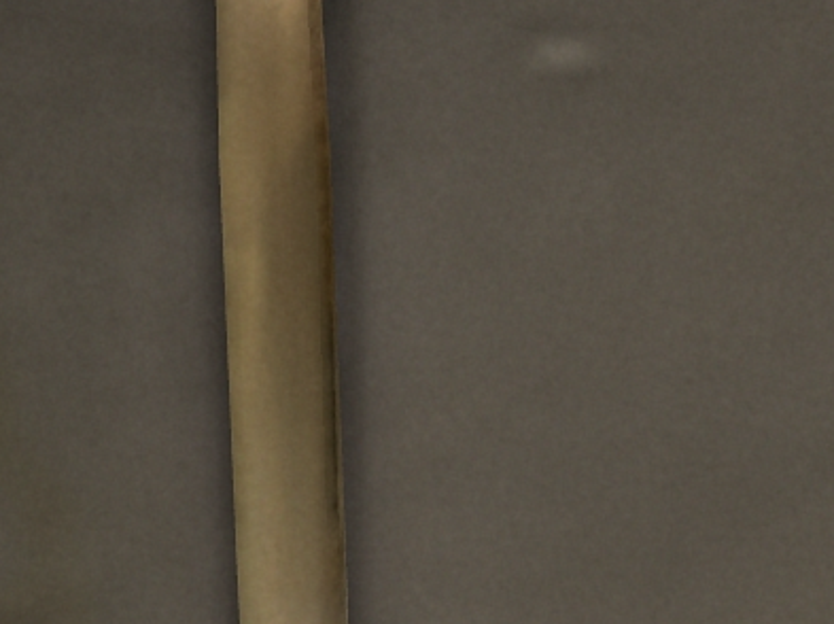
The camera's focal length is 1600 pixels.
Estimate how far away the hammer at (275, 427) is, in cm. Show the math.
Actual span ~ 2.5 cm
Opposite edges: (231, 429), (341, 425)
Span in pixels = sqrt((341 - 231)**2 + (429 - 425)**2) = 110 px
Distance from the camera = focal length * actual span / span in pixels = 1600 * 2.5 / 110 = 36.4 cm
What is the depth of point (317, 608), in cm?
38.5
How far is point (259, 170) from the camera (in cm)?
35.4
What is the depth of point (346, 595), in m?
0.396
